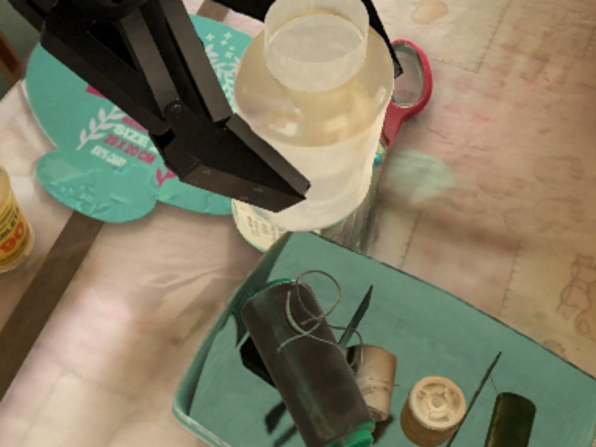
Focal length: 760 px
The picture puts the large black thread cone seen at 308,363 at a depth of 45 centimeters.
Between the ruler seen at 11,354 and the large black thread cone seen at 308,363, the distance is 23 centimeters.
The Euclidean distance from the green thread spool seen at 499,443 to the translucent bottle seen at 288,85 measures 32 centimeters.
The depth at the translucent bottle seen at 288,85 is 25 centimeters.
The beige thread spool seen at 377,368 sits 49 centimeters from the camera.
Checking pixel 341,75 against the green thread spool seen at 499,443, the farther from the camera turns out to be the green thread spool seen at 499,443.
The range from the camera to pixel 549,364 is 47 centimeters.
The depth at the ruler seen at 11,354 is 53 centimeters.
